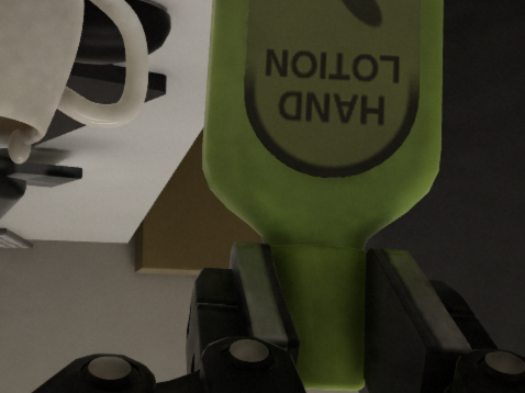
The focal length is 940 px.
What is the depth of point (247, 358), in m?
0.119
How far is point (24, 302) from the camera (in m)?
1.982
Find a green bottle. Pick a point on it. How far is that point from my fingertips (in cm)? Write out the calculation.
Where the fingertips would meet: at (310, 293), depth ≈ 16.8 cm
Green bottle: at (299, 48), depth ≈ 16.5 cm
Forward = object depth - fingertip depth = 16.5 - 16.8 = -0.3 cm
Right of the fingertips ≈ -0.3 cm
Down from the fingertips ≈ -4.4 cm
Straight-line distance = sqrt(forward^2 + right^2 + down^2) = sqrt((-0.3)^2 + (-0.3)^2 + (-4.4)^2) = 4.4 cm
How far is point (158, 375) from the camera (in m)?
1.981
